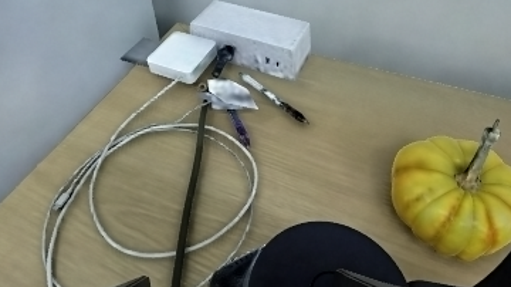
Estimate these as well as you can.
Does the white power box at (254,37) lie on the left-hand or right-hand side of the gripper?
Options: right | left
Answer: right
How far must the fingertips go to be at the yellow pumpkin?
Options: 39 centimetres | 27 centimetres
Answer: 27 centimetres
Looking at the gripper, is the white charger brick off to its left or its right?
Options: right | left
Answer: left
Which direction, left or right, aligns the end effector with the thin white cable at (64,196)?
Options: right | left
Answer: left
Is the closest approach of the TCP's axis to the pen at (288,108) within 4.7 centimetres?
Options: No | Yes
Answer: No
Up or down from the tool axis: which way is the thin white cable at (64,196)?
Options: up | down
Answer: down
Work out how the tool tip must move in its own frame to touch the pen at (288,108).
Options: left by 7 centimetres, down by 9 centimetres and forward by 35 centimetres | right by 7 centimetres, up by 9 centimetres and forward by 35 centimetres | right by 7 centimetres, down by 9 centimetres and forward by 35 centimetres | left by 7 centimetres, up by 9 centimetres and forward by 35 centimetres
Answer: right by 7 centimetres, down by 9 centimetres and forward by 35 centimetres
